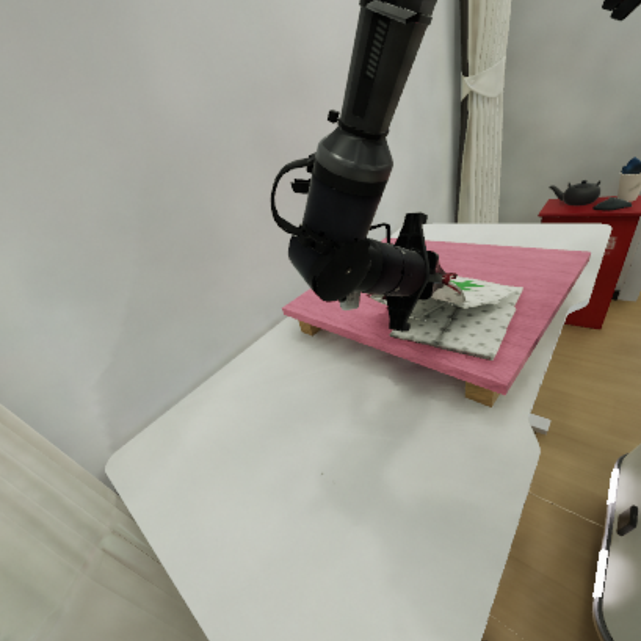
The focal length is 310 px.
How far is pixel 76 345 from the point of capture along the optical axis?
1.661 ft

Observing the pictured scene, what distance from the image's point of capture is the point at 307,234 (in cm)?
26.4

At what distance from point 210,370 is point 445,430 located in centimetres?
51.3

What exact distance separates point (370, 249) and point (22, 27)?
21.39 inches

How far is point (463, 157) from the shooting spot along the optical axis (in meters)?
1.46

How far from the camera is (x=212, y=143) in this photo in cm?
62.4

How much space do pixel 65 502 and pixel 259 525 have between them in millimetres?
267

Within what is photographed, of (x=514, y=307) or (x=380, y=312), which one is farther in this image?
(x=380, y=312)

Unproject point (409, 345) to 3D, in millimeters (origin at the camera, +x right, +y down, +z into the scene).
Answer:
(146, 44, 523)

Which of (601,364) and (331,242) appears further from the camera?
(601,364)

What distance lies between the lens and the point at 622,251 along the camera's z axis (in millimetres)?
1373

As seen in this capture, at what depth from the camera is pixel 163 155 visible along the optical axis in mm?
560

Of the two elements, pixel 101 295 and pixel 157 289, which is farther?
pixel 157 289

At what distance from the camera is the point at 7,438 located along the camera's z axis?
34.8 centimetres

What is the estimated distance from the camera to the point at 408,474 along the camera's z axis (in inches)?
16.55

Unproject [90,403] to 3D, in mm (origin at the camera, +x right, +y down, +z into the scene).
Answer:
(-415, 151, 537)

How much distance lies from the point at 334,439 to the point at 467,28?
156.9 centimetres

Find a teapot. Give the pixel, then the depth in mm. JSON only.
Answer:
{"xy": [575, 199], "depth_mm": 1420}
